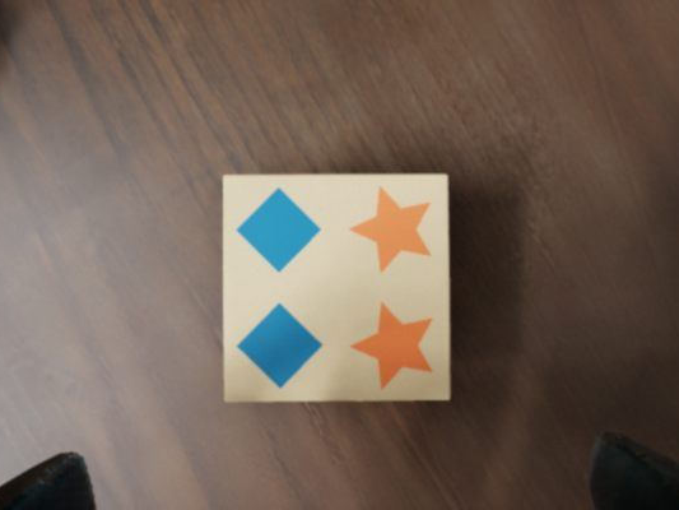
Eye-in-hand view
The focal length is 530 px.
- is the toy cube @ (375, 304) behind the point at (111, 228) depth-wise
Answer yes or no.
- No
- What distance separates the toy cube @ (375, 304) from the point at (646, 43)? Tell me briefly.
- Roughly 12.9 cm.
- distance from camera to the point at (389, 434)? Tell me briefly.
- That's 16.5 cm.
- What distance separates the point at (646, 43) from the camera? Tell me briefly.
- Depth: 16.8 cm.
